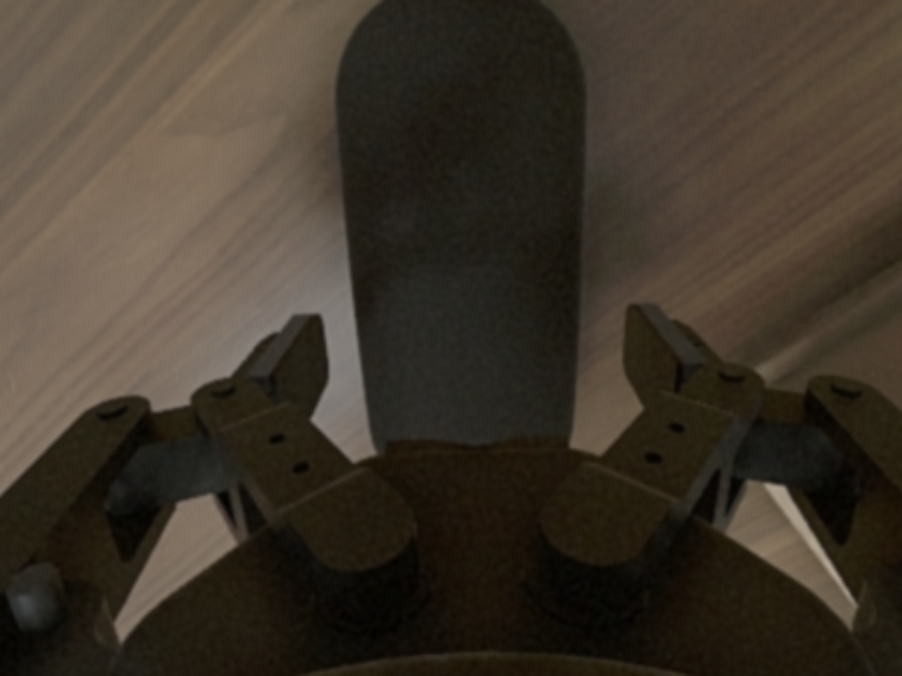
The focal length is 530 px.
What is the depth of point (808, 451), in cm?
9.8
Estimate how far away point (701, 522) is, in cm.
7.2
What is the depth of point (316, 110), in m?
0.170
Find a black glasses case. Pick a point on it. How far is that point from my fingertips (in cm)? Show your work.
Where the fingertips would meet: at (474, 331), depth ~ 15.7 cm
Black glasses case: at (441, 232), depth ~ 14.4 cm
Forward = object depth - fingertip depth = 14.4 - 15.7 = -1.3 cm
Right of the fingertips ~ -0.9 cm
Down from the fingertips ~ -2.8 cm
Distance = sqrt(forward**2 + right**2 + down**2) = sqrt((-1.3)**2 + (-0.9)**2 + (-2.8)**2) = 3.2 cm
